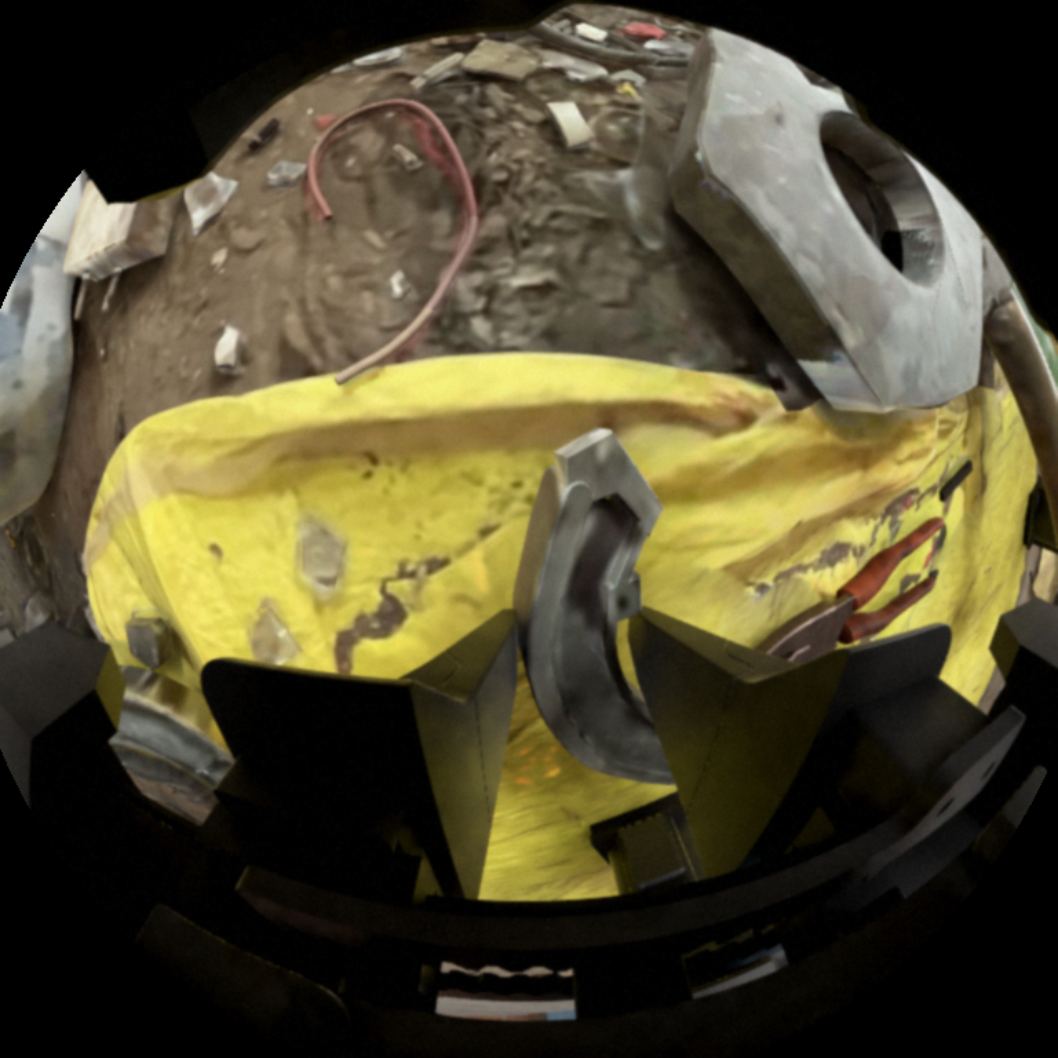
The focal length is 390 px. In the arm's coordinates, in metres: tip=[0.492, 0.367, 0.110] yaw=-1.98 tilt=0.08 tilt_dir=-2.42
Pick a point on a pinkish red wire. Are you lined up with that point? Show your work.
Pinkish red wire: pixel (404, 335)
Where the gripper would land: (554, 589)
Gap right in the picture ≈ -0.045 m
Gap up in the picture ≈ 0.083 m
Picture right, in the arm's axes = (cos(yaw), sin(yaw)) = (cos(-1.98), sin(-1.98)) = (-0.398, -0.917)
Picture up, in the arm's axes = (-sin(yaw), cos(yaw)) = (0.917, -0.398)
Move = gap right × picture right + gap up × picture up = -0.045 × (-0.398, -0.917) + 0.083 × (0.917, -0.398) = (0.094, 0.008) m
Goal = tip + move = (0.492, 0.367) + (0.094, 0.008) = (0.586, 0.375) m
Length of the move = √(0.094² + 0.008²) = 0.094 m
Lined up (within 0.02 m)? 0.094 ≥ 0.02, so no
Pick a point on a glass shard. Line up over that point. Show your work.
Glass shard: pixel (211, 214)
Where the gripper would land: (554, 589)
Gap right in the picture ≈ -0.133 m
Gap up in the picture ≈ 0.154 m
Picture right, in the arm's axes = (cos(yaw), sin(yaw)) = (cos(-1.98), sin(-1.98)) = (-0.398, -0.917)
Picture up, in the arm's axes = (-sin(yaw), cos(yaw)) = (0.917, -0.398)
Move = gap right × picture right + gap up × picture up = -0.133 × (-0.398, -0.917) + 0.154 × (0.917, -0.398) = (0.194, 0.061) m
Goal = tip + move = (0.492, 0.367) + (0.194, 0.061) = (0.686, 0.428) m
Length of the move = √(0.194² + 0.061²) = 0.203 m
Lined up to begin with (within 0.02 m)? 0.203 ≥ 0.02, so no
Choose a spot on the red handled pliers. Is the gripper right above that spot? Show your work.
Red handled pliers: pixel (802, 628)
Where the gripper would land: (554, 589)
Gap right in the picture ≈ 0.118 m
Gap up in the picture ≈ -0.031 m
Picture right, in the arm's axes = (cos(yaw), sin(yaw)) = (cos(-1.98), sin(-1.98)) = (-0.398, -0.917)
Picture up, in the arm's axes = (-sin(yaw), cos(yaw)) = (0.917, -0.398)
Move = gap right × picture right + gap up × picture up = 0.118 × (-0.398, -0.917) + (-0.031) × (0.917, -0.398) = (-0.075, -0.096) m
Goal = tip + move = (0.492, 0.367) + (-0.075, -0.096) = (0.417, 0.271) m
Length of the move = √((-0.075)² + (-0.096)²) = 0.122 m
Lined up (within 0.02 m)? 0.122 ≥ 0.02, so no
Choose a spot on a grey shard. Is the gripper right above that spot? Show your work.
Grey shard: pixel (325, 558)
Where the gripper would land: (554, 589)
Gap right in the picture ≈ -0.079 m
Gap up in the picture ≈ 0.011 m
Picture right, in the arm's axes = (cos(yaw), sin(yaw)) = (cos(-1.98), sin(-1.98)) = (-0.398, -0.917)
Picture up, in the arm's axes = (-sin(yaw), cos(yaw)) = (0.917, -0.398)
Move = gap right × picture right + gap up × picture up = -0.079 × (-0.398, -0.917) + 0.011 × (0.917, -0.398) = (0.042, 0.068) m
Goal = tip + move = (0.492, 0.367) + (0.042, 0.068) = (0.534, 0.435) m
Length of the move = √(0.042² + 0.068²) = 0.080 m
Lined up (within 0.02 m)? 0.080 ≥ 0.02, so no
